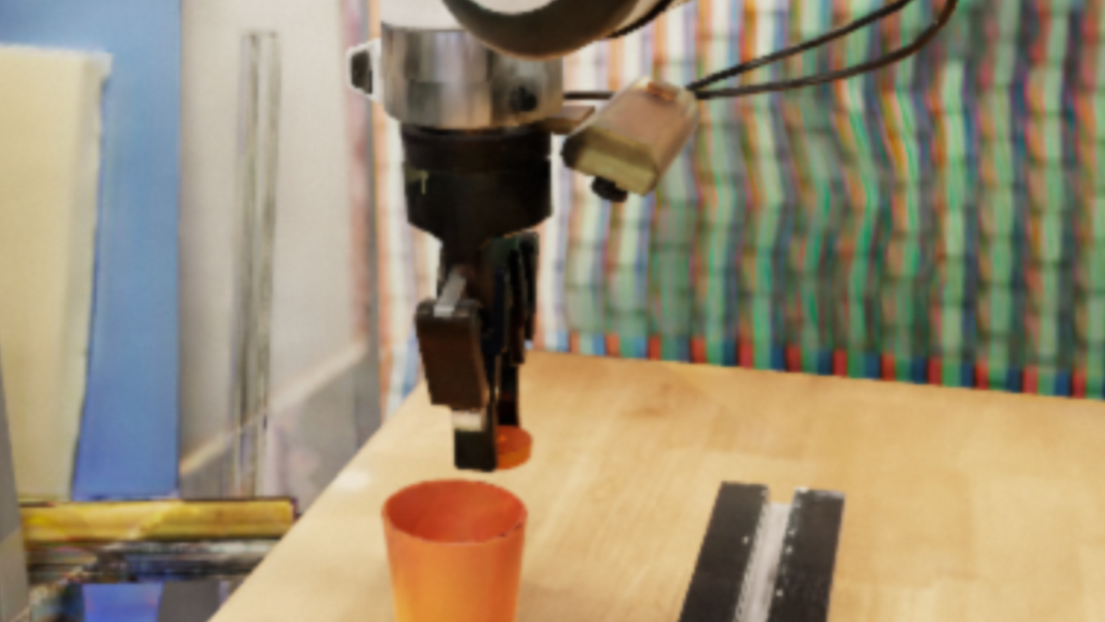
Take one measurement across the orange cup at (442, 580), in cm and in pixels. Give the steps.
Real size: about 6.8 cm
Opposite edges: (390, 580), (520, 580)
Size in the image = 520 - 390 = 130 px
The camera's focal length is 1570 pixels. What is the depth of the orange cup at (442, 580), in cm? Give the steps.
Distance from the camera = focal length * real size / size in the image = 1570 * 6.8 / 130 = 82.1 cm
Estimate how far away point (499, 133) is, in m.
0.748
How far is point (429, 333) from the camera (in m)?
0.738
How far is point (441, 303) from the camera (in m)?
0.740
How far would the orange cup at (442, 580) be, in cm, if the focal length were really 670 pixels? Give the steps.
Distance from the camera = focal length * real size / size in the image = 670 * 6.8 / 130 = 35.0 cm
